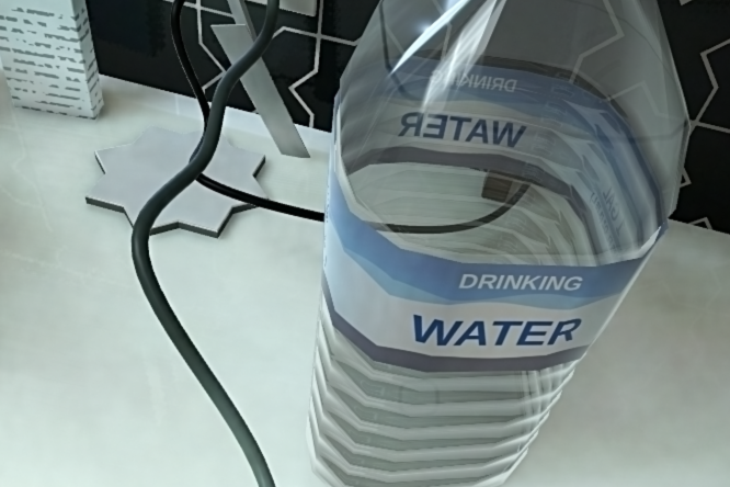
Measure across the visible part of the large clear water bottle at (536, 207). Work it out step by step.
True size ≈ 12.6 cm
Endpoints: (326, 188), (667, 219)
Size in the image = √((667 - 326)² + (219 - 188)²) = 342 px
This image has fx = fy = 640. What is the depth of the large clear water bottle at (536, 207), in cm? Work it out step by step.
Depth = focal length · true size / size in the image = 640 · 12.6 / 342 = 23.6 cm
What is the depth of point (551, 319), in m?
0.249
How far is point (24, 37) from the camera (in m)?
0.510
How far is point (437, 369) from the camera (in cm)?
26.1
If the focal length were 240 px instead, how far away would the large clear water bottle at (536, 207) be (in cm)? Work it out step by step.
Depth = focal length · true size / size in the image = 240 · 12.6 / 342 = 8.8 cm
